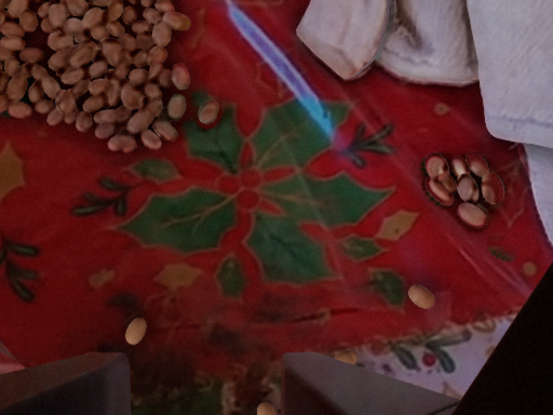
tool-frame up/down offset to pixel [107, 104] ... Up 1 inch.
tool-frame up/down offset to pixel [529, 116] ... Up 1 inch.
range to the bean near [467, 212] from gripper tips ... 9 inches.
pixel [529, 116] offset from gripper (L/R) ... Right 4 inches.
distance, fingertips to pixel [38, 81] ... 10 inches.
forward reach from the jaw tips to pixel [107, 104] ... 9 inches.
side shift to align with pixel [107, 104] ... Left 2 inches.
